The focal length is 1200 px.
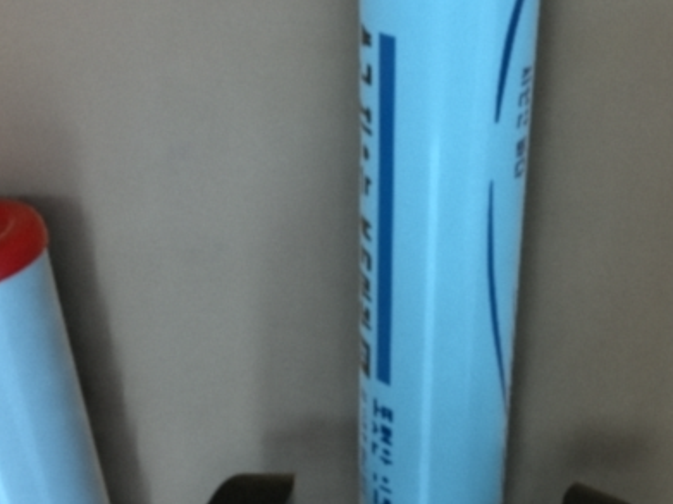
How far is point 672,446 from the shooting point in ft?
0.484

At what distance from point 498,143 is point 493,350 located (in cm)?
2.4

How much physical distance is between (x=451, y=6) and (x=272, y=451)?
69mm

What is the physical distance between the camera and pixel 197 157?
137 millimetres

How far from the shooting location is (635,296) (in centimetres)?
13.9

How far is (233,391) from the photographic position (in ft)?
0.495

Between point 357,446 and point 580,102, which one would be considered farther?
point 357,446

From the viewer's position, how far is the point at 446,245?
0.389 feet

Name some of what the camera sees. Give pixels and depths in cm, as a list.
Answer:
- blue-capped white marker (436, 116): 11.3 cm

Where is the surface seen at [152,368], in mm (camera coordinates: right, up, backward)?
(-23, -15, -151)

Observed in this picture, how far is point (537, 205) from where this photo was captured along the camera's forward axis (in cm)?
13.5

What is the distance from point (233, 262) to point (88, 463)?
30 millimetres

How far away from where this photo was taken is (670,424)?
0.146m

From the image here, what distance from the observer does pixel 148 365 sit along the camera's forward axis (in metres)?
0.150

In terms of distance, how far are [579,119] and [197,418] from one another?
0.061m

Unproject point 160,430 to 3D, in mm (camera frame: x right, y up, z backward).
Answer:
(-23, -23, -155)
